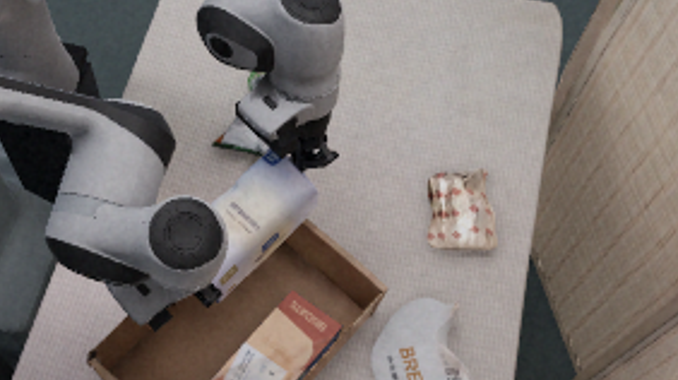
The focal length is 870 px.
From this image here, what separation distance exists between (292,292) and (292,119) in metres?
0.364

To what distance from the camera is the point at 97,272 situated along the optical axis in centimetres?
84.9

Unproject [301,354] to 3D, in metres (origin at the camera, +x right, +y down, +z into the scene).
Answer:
(-0.055, 0.242, 1.293)

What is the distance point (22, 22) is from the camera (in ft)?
4.241

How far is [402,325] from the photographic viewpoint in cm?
135.6

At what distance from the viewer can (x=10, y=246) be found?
1.550 metres

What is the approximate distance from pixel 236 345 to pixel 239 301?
69 millimetres

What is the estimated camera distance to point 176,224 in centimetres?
82.0

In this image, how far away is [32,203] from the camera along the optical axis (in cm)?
159.5

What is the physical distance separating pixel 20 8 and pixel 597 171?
1.138 m

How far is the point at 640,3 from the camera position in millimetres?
1521

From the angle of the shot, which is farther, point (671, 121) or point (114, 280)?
point (671, 121)

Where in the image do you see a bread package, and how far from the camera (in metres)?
(409, 342), 1.332 metres

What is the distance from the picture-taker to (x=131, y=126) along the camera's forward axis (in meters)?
0.860

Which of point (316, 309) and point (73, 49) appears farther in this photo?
point (73, 49)

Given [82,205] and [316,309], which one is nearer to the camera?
[82,205]

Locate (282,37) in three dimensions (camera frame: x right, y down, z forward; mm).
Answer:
(-64, -173, 978)

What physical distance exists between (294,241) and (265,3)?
20.18 inches
